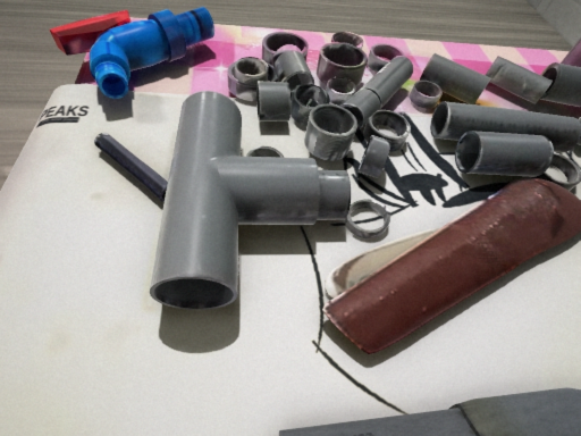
What would the gray pipe offcut at (532, 84) measure tip to tip? Reply in plain English.
Answer: 44mm or so.
Could you tell me how far apart the blue plastic tap at (119, 45) and the gray pipe offcut at (532, 84) really are? Reply in plain English.
Answer: It comes to 299mm.
